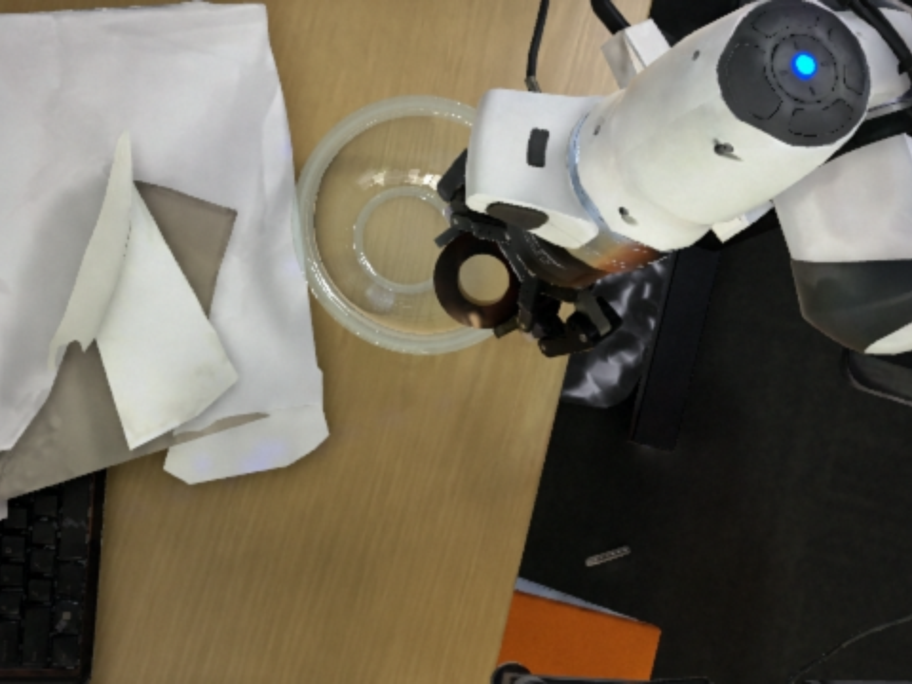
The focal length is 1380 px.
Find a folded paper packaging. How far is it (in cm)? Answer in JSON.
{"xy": [170, 259], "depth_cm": 92.9}
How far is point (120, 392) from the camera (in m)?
0.902
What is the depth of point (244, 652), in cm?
97.1
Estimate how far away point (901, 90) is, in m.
0.661
